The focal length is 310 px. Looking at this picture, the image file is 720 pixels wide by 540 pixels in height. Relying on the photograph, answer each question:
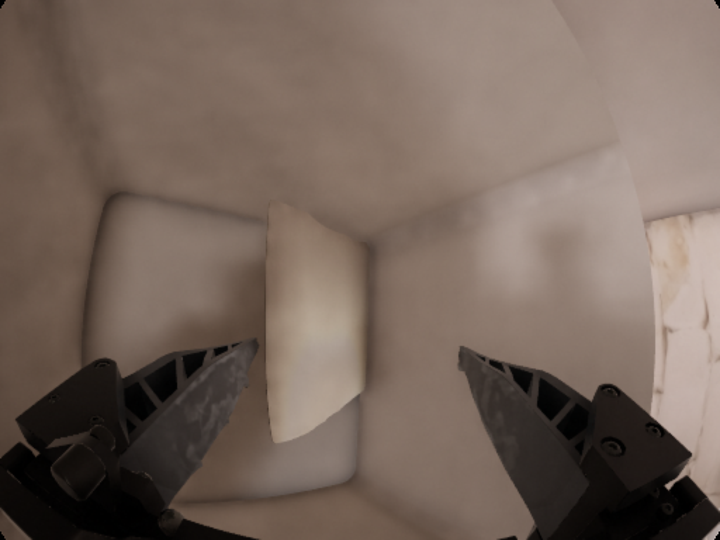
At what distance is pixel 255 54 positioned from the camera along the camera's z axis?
83mm

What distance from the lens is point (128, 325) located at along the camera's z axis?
151mm

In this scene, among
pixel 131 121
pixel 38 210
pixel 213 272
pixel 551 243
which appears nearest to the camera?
pixel 38 210

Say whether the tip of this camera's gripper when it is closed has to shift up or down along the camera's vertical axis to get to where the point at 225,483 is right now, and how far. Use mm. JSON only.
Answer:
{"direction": "down", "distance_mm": 113}

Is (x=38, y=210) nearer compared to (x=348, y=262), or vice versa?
(x=38, y=210)

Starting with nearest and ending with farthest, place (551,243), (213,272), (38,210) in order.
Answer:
(38,210) → (551,243) → (213,272)

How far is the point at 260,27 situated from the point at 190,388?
10.8 centimetres

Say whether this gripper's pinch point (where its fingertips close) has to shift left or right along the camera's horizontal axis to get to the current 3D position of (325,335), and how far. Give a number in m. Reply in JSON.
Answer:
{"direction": "left", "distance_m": 0.018}

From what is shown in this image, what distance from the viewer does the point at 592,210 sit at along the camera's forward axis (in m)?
0.131

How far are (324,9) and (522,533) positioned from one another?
0.264 m

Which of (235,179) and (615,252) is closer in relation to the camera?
(615,252)

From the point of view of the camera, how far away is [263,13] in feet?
0.221

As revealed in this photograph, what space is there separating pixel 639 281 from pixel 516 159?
0.299 ft

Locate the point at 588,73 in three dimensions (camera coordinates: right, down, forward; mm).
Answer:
(89, -76, 78)

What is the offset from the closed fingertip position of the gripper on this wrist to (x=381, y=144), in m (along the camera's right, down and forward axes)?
(0.011, -0.097, 0.016)

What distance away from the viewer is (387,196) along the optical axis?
184 mm

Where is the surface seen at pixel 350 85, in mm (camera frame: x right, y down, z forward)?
(-3, -69, 100)

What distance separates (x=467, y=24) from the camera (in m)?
0.071

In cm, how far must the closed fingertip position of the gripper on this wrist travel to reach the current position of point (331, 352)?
5.8

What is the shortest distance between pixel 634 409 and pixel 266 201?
203 millimetres

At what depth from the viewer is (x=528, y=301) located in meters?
0.155

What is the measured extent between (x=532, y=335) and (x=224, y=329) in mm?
191

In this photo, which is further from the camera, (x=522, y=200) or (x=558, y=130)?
(x=522, y=200)

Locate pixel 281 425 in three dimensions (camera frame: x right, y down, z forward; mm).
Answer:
(-34, 67, 118)

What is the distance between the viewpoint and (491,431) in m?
0.080

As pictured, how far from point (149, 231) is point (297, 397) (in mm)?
141

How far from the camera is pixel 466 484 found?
0.155m
